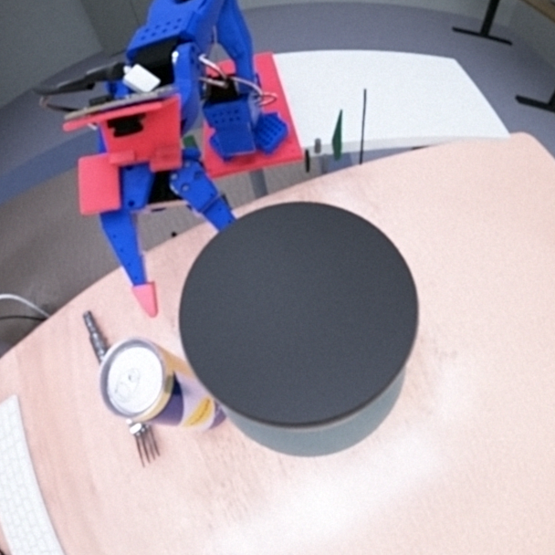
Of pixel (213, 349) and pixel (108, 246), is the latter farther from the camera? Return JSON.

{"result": true}

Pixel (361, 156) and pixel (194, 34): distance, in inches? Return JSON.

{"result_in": 9.6}

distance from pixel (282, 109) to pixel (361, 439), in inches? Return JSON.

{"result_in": 19.5}

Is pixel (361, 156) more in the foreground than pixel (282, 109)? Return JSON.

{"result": true}

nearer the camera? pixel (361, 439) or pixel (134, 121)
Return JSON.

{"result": "pixel (361, 439)"}

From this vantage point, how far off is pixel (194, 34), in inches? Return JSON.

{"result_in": 7.1}

